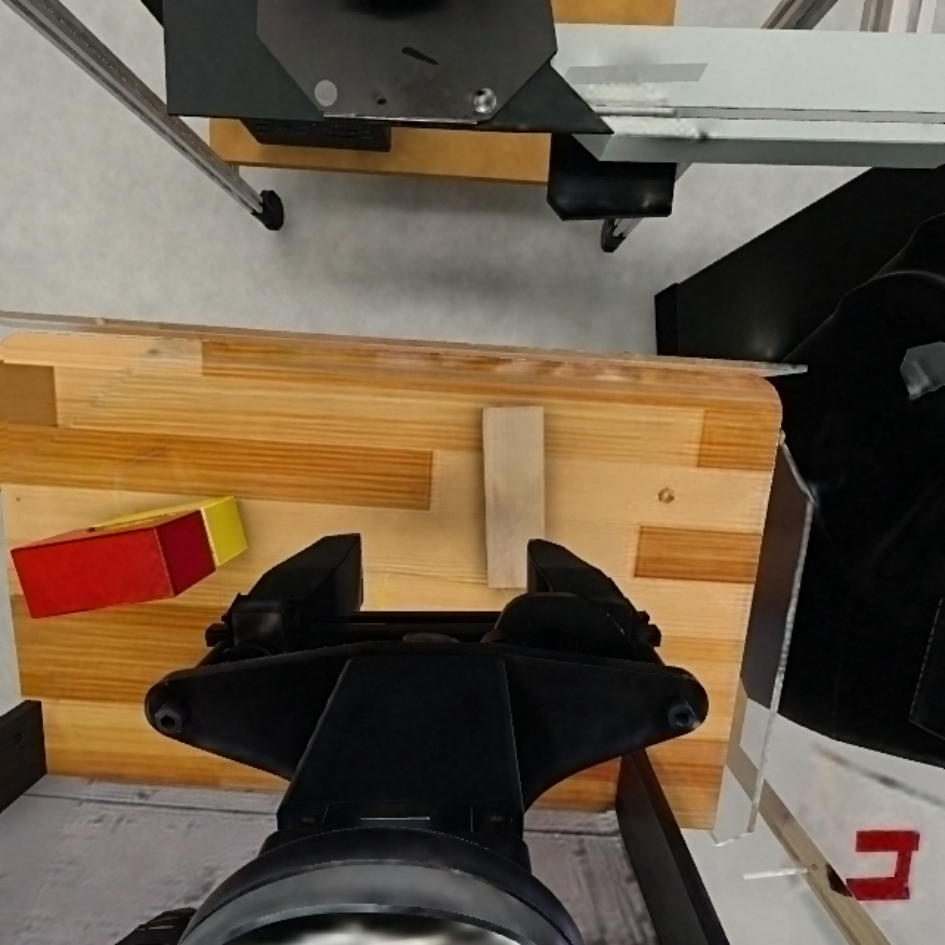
need to line up on the wooden rectangular block @ (510, 456), how much each way
[cm] Roughly is fine.
=> It needs 3 centimetres right and 2 centimetres up.
How much more must the gripper move forward for its fingers to be level with point (863, 394) in cm? Roughly is fine.
=> Estimated 19 centimetres.
How much further along its pointing direction must the tool tip go to reach the level of the red arch in cm? Roughly is fine.
=> 3 centimetres or so.
